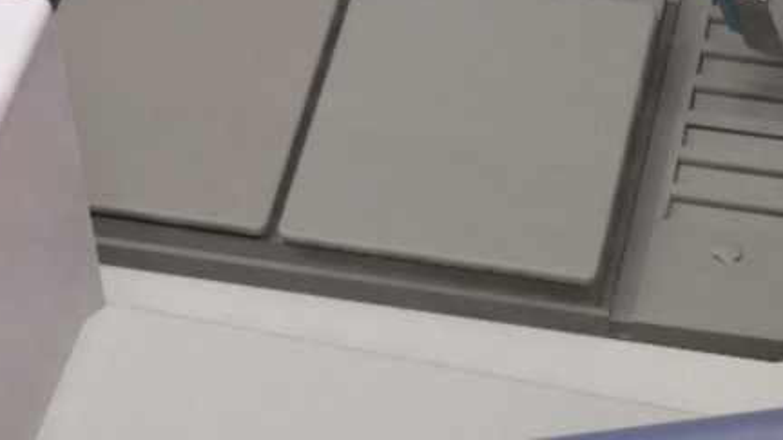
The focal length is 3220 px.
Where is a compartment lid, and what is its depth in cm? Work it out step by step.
Position in the image: (388, 160)
Opposite edges: (324, 82), (626, 151)
Apparent size = sqrt((626 - 324)^2 + (151 - 82)^2) = 310 px
Real size ≈ 4.1 cm
Depth = focal length * real size / apparent size = 3220 * 4.1 / 310 = 42.6 cm
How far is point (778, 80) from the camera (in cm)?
42.8
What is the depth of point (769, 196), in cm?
41.3
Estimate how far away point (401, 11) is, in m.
0.429
